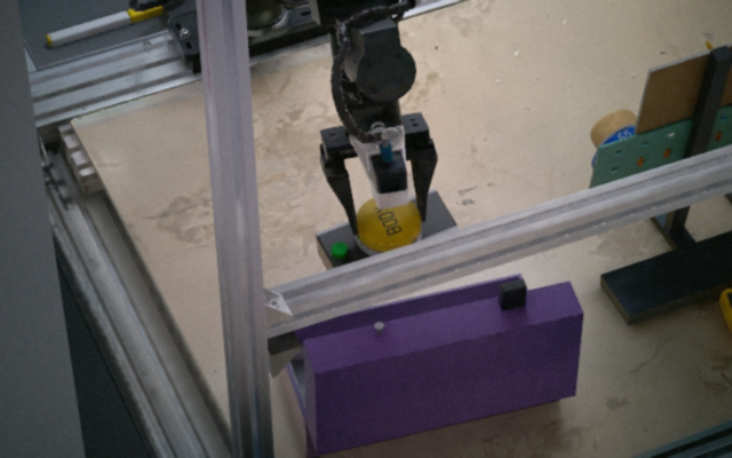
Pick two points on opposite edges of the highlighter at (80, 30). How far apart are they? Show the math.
Real span ≈ 10.1 cm
Edges: (47, 41), (128, 16)
Span in the image = √((128 - 47)² + (41 - 16)²) = 85 px
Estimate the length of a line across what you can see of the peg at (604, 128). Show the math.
Real span ≈ 5.2 cm
Edges: (590, 138), (632, 112)
Span in the image = √((632 - 590)² + (138 - 112)²) = 49 px
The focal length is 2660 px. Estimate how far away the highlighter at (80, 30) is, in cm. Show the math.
Distance from the camera = focal length · real span / span in the image = 2660 · 10.1 / 85 = 316.1 cm
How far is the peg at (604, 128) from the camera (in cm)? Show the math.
Distance from the camera = focal length · real span / span in the image = 2660 · 5.2 / 49 = 282.3 cm
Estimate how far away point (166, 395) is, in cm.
277.5
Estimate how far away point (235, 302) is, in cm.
219.9
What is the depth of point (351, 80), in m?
2.510
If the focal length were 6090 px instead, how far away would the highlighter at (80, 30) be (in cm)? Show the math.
Distance from the camera = focal length · real span / span in the image = 6090 · 10.1 / 85 = 723.6 cm
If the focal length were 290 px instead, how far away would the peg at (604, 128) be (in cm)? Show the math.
Distance from the camera = focal length · real span / span in the image = 290 · 5.2 / 49 = 30.8 cm
